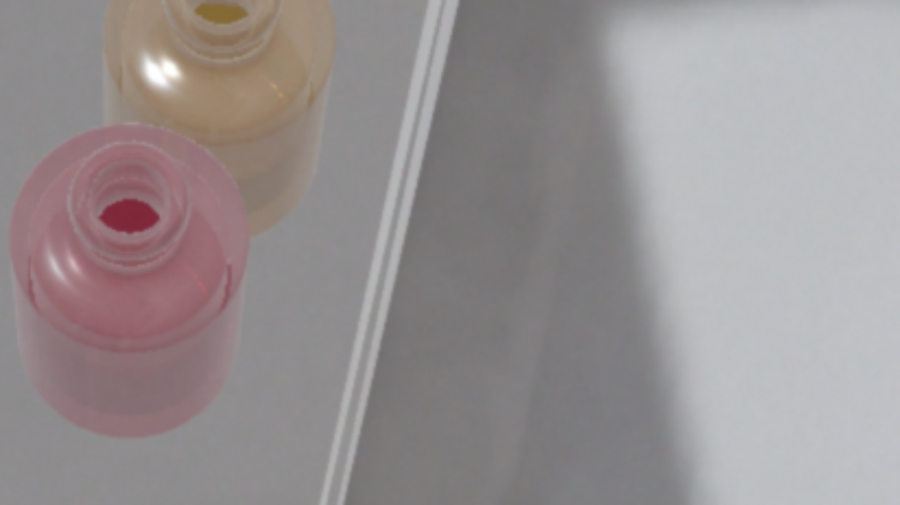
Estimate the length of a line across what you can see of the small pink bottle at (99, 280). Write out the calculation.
True span ≈ 2.5 cm
Edges: (13, 280), (246, 280)
Span in the image = 246 - 13 = 233 px
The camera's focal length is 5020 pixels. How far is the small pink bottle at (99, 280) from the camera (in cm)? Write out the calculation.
Depth = focal length * true span / span in the image = 5020 * 2.5 / 233 = 53.9 cm
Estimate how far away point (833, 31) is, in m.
0.582
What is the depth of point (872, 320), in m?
0.569
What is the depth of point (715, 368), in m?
0.567
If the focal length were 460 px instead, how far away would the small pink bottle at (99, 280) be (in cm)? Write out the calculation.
Depth = focal length * true span / span in the image = 460 * 2.5 / 233 = 4.9 cm
